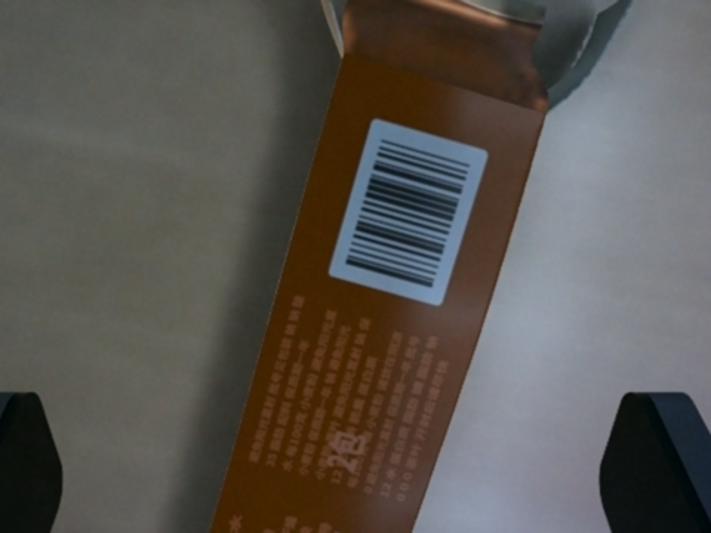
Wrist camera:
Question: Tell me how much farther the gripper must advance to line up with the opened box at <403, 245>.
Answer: about 2.8 inches

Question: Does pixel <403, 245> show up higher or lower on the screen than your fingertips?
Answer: higher

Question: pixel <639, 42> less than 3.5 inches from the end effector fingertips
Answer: no

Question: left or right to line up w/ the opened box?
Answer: right

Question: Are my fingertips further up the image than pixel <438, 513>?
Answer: yes

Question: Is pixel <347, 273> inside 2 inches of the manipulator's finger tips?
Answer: no

